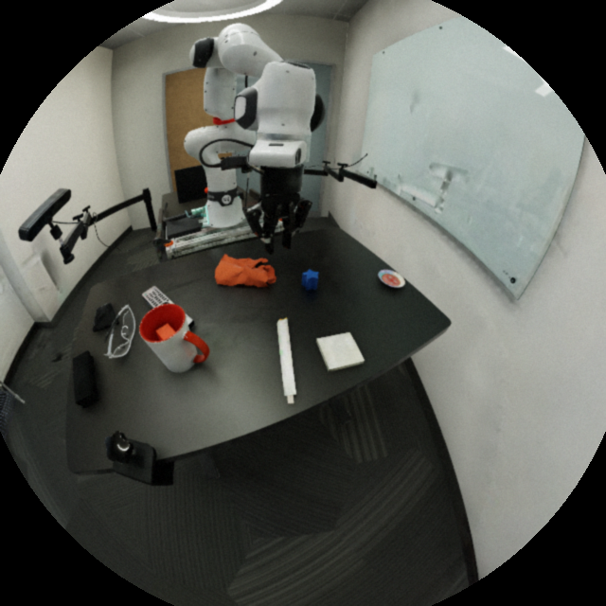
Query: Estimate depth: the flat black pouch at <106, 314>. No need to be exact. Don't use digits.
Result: Forty-four centimetres.
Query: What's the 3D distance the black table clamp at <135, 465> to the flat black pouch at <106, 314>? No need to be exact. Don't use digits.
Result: Forty-two centimetres.
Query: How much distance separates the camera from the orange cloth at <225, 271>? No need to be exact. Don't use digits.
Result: Fifty-eight centimetres.
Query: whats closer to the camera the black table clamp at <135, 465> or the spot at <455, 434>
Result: The black table clamp at <135, 465>.
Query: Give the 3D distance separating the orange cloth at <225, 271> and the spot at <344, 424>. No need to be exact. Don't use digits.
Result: One hundred centimetres.
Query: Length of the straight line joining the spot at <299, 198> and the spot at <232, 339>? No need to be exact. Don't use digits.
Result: Thirty-one centimetres.
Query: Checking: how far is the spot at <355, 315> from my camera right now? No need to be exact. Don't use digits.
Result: Fifty-four centimetres.
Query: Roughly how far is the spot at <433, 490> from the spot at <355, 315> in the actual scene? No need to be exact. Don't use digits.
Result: One hundred fourteen centimetres.
